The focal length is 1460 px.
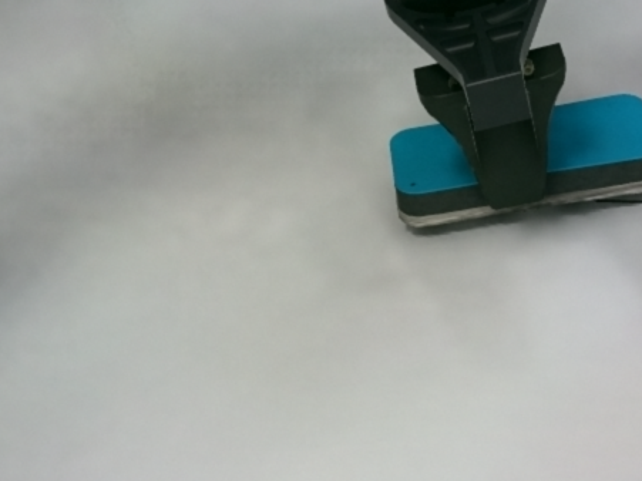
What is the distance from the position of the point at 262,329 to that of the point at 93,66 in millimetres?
258

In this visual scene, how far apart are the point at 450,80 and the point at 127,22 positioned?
0.318 metres

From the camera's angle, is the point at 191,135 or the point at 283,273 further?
the point at 191,135

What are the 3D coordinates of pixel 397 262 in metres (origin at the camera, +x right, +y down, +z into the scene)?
(0.031, 0.009, 0.598)

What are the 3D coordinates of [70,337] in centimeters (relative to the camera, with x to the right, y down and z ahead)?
(-10.2, 4.0, 59.2)

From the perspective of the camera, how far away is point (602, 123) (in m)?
0.611

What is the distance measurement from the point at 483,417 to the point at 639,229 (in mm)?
122

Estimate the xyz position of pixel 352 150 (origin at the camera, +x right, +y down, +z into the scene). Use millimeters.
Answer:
(14, -41, 672)

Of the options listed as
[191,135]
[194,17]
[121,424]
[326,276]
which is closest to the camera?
[121,424]

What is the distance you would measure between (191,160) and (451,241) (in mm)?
147

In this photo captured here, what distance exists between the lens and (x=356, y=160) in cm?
66.5

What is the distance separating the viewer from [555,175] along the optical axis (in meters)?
0.592

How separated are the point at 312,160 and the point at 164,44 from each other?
156 mm

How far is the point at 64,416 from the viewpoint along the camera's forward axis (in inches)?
21.80

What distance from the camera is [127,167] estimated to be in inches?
27.21

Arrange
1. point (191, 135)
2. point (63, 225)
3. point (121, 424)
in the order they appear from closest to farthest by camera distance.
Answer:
1. point (121, 424)
2. point (63, 225)
3. point (191, 135)

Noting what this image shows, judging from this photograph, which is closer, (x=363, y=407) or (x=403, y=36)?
(x=363, y=407)

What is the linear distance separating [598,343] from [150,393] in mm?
169

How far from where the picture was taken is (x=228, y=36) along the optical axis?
78.1 centimetres

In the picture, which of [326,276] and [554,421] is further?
[326,276]

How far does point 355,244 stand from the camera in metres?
0.613

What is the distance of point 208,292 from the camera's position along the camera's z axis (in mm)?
602

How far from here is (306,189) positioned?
65.1cm
